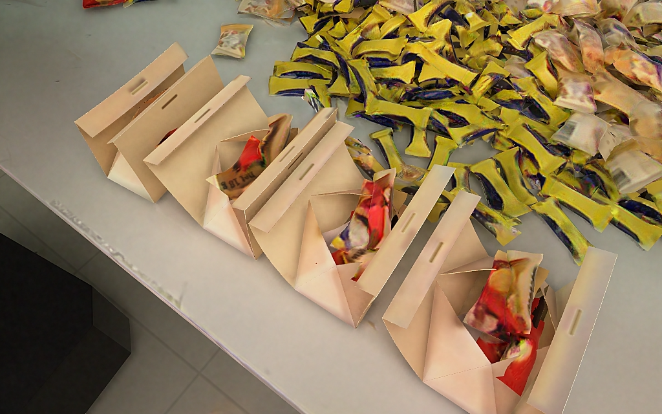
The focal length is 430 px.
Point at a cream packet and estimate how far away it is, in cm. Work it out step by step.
Position in the image: (586, 131)
Endpoints: (565, 122), (599, 142)
Size in pixels = sqrt((599 - 565)**2 + (142 - 122)**2) = 39 px
Actual size ~ 3.7 cm
Depth = focal length * actual size / size in pixels = 430 * 3.7 / 39 = 40.8 cm
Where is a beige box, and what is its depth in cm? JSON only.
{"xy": [320, 184], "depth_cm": 38.1}
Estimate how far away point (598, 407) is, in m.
0.320
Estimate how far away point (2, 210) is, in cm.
126.9
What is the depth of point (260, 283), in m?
0.368
